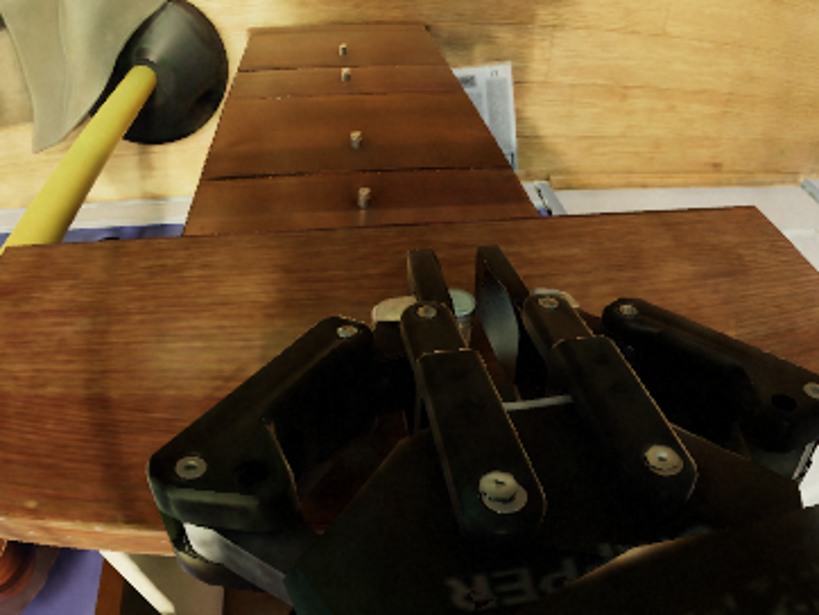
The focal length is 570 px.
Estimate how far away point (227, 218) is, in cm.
54.5
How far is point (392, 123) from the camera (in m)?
0.716
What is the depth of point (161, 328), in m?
0.174
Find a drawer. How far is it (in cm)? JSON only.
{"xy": [326, 41], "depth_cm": 101.1}
